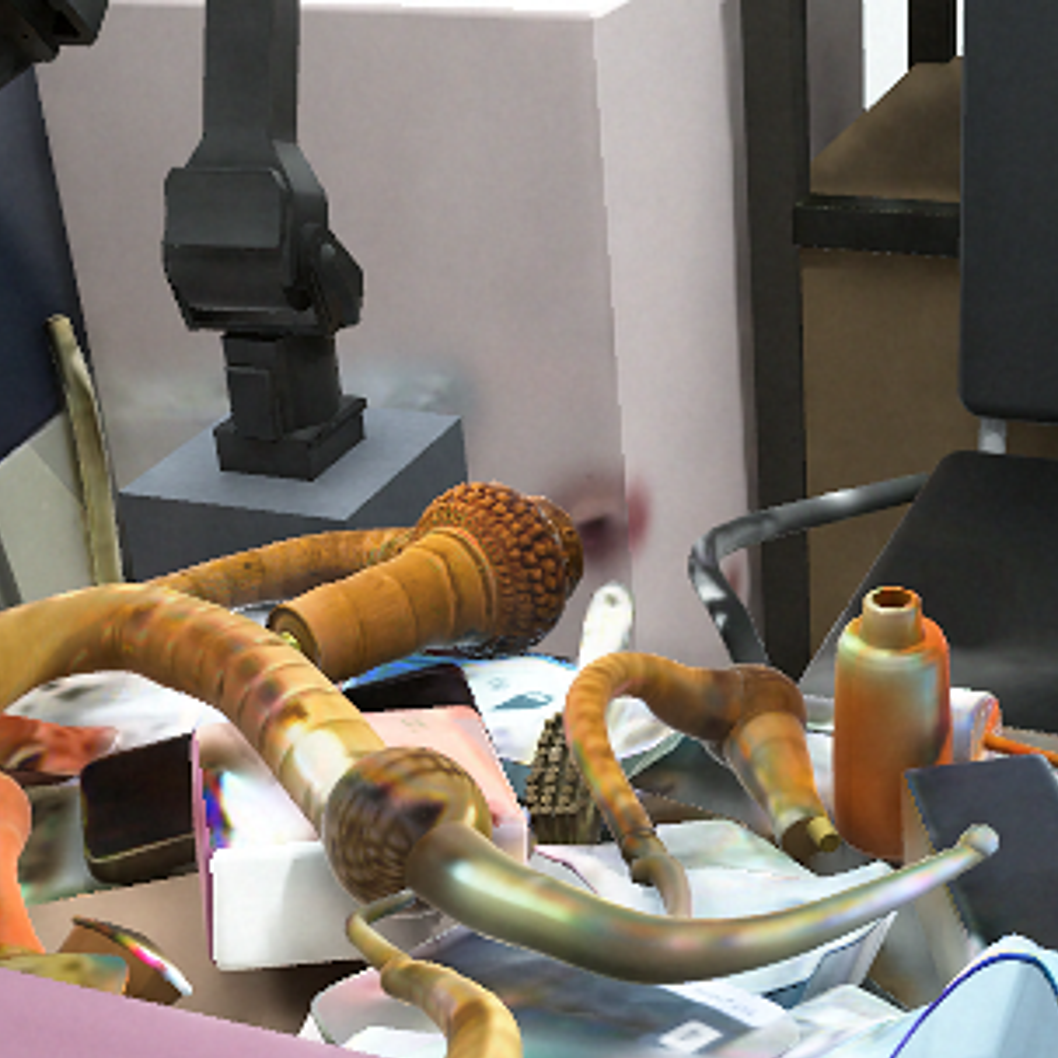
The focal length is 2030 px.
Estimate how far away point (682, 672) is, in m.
0.801
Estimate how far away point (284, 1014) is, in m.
0.699
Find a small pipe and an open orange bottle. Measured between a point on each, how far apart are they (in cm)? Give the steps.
Small pipe: pixel (745, 696), depth ~ 80.2 cm
Open orange bottle: pixel (878, 651), depth ~ 73.5 cm
Gap in the image plane ~ 5.0 cm
Depth gap = 80.2 - 73.5 = 6.7 cm
Total distance = sqrt(gap in the image plane**2 + depth gap**2) = sqrt(5.0**2 + 6.7**2) = 8.4 cm
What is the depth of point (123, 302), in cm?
168.5
